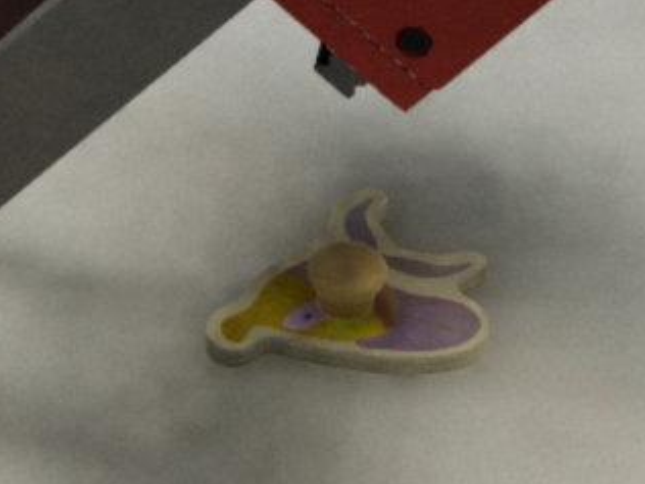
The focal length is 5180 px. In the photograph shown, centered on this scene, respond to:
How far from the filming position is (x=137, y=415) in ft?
2.851

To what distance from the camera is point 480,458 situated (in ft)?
2.836

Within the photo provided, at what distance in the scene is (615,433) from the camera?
872 millimetres

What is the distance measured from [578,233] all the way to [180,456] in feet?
0.318

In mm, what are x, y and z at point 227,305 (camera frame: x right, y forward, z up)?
(-16, 889, -11)

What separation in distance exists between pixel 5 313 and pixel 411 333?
7.0 cm

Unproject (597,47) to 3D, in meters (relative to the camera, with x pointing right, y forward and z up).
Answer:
(0.051, 0.967, 0.036)

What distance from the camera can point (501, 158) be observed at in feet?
3.071

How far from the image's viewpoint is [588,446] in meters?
0.869

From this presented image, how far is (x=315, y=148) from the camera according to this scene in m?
0.936

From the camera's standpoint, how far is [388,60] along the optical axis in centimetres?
75.1

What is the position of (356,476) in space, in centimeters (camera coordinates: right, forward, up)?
(0.6, 85.9, -3.9)

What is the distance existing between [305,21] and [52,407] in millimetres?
141

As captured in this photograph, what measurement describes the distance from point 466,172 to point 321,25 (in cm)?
18.6

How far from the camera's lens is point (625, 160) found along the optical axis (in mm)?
937

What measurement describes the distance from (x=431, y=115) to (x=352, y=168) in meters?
0.023

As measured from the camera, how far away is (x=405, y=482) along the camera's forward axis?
33.78 inches
